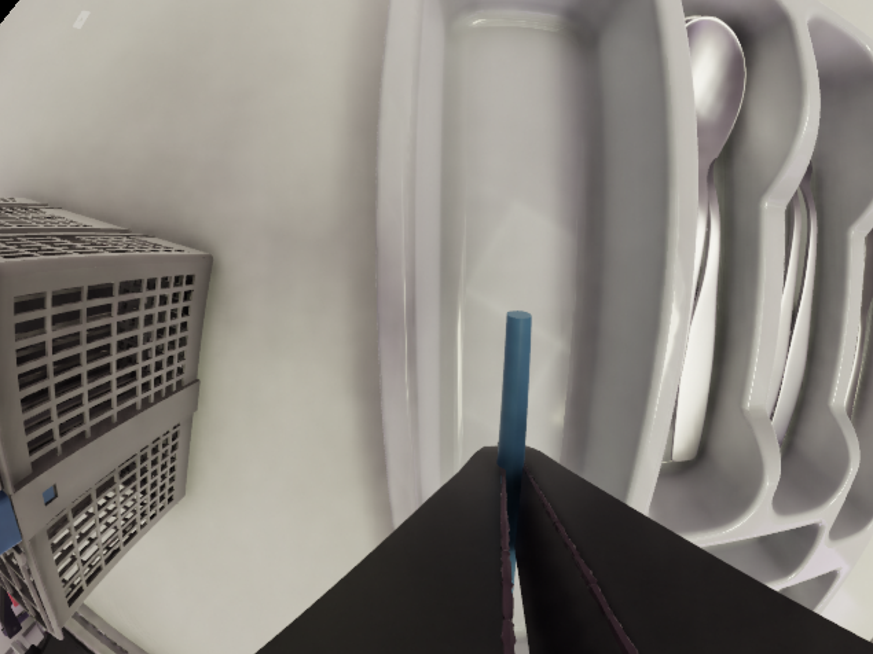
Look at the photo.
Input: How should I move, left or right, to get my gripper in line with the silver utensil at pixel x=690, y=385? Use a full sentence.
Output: Relative to the gripper, the silver utensil at pixel x=690, y=385 is on the right.
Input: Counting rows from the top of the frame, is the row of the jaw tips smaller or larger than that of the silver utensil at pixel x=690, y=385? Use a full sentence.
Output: The row number is larger for the jaw tips.
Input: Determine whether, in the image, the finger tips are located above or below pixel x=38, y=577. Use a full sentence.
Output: The finger tips appear above pixel x=38, y=577 in the image.
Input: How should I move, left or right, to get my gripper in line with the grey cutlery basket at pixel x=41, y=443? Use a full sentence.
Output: Relative to the gripper, the grey cutlery basket at pixel x=41, y=443 is on the left.
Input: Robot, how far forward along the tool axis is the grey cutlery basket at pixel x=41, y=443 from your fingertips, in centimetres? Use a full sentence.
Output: Looking down the gripper's axis, the fingertips are behind the grey cutlery basket at pixel x=41, y=443 by 0.7 cm.
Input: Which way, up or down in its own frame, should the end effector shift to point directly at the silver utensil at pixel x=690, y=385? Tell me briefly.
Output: Shift down.
